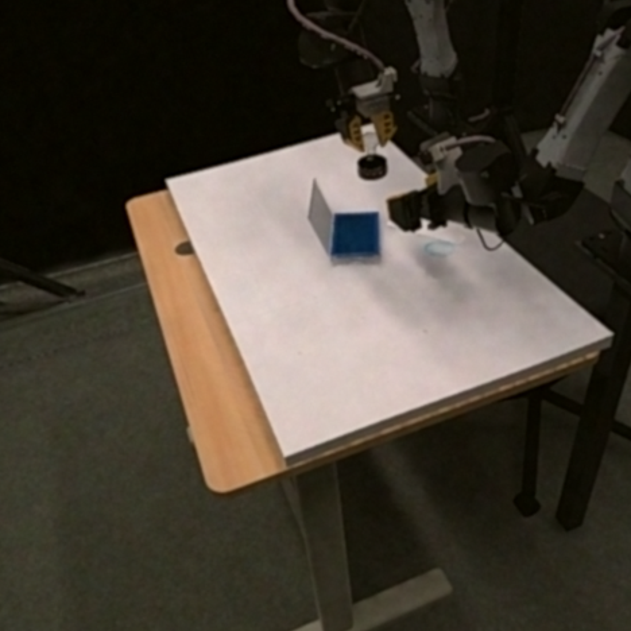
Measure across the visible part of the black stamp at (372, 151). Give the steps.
True size ~ 7.1 cm
Endpoints: (372, 132), (372, 175)
Size in pixels = 175 - 132 = 43 px
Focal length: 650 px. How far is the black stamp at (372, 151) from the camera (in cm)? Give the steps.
Depth = focal length * true size / size in pixels = 650 * 7.1 / 43 = 107.3 cm
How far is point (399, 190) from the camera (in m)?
1.289
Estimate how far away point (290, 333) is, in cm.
99.3
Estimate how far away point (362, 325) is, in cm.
99.3
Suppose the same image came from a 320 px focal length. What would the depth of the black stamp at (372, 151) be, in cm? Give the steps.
Depth = focal length * true size / size in pixels = 320 * 7.1 / 43 = 52.8 cm
